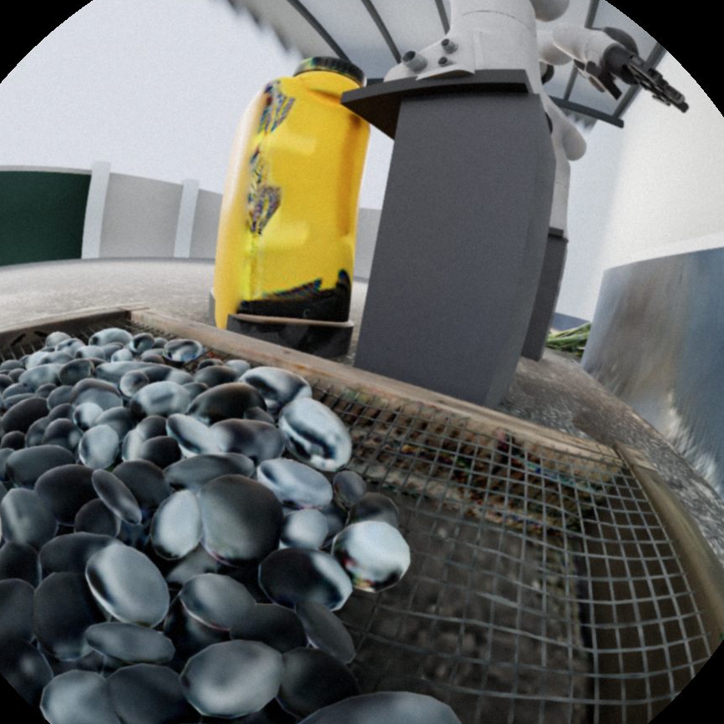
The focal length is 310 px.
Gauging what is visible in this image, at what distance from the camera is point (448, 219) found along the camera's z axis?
0.804 feet

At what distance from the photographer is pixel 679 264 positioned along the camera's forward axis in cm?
33.0

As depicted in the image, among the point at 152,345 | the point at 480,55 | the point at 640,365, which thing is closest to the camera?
the point at 152,345

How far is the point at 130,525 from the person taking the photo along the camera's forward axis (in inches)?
2.26

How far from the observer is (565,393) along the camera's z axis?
440 mm

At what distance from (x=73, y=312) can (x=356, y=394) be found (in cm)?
60.0

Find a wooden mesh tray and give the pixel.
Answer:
[505,463]

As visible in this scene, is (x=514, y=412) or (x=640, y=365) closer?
(x=514, y=412)

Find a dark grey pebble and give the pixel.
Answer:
[109, 486]

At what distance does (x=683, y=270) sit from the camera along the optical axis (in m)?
0.318

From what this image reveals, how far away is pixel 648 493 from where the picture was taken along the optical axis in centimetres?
8.5

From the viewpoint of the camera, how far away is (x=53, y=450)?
5.8cm

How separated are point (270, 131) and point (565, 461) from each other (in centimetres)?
38.4

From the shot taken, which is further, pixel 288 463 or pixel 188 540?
pixel 288 463

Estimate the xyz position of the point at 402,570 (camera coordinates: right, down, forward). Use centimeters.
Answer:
(0.9, 4.6, 5.9)

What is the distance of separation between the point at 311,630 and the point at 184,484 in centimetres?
4.9

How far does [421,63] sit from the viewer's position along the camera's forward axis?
0.225 metres

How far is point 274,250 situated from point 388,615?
1.091 ft

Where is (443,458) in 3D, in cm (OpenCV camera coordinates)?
(4.0, 4.7, 14.5)
